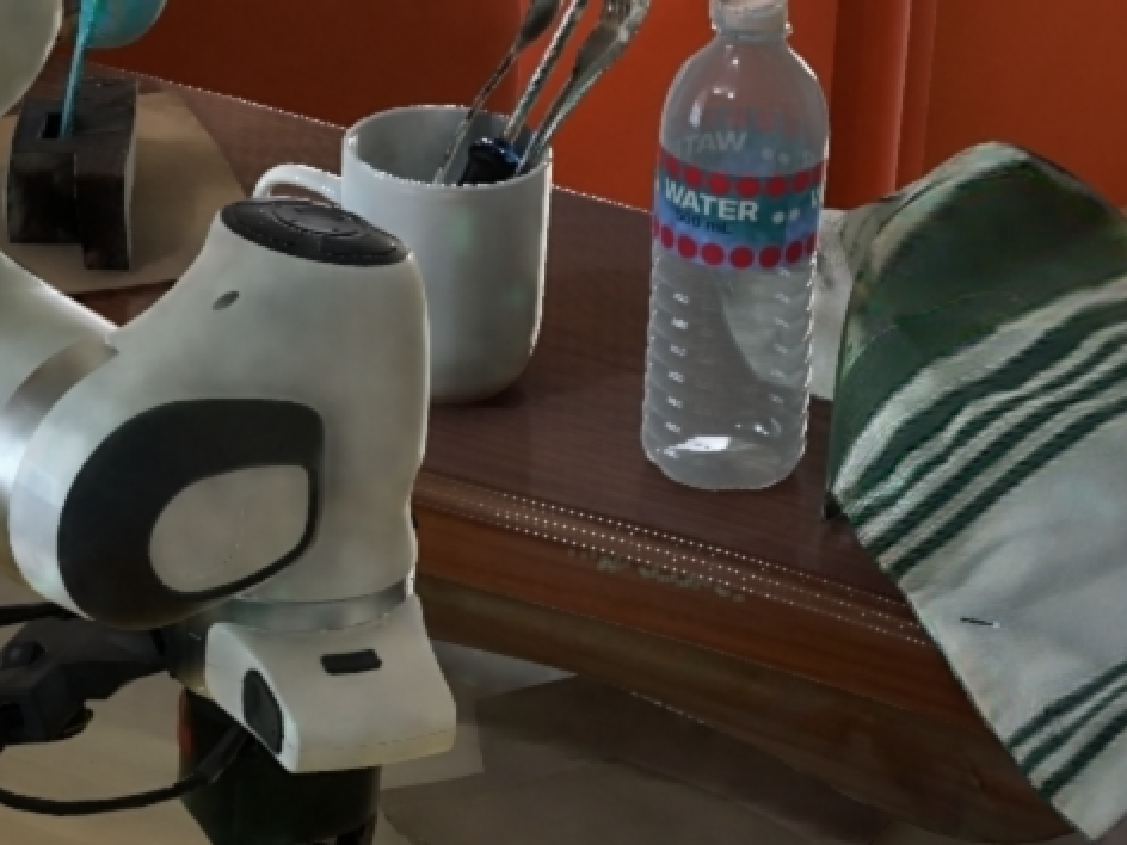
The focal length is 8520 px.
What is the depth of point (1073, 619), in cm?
324.4
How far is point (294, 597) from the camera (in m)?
3.027
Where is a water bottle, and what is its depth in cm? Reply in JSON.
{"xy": [746, 418], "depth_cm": 332.4}
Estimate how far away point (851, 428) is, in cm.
328.4
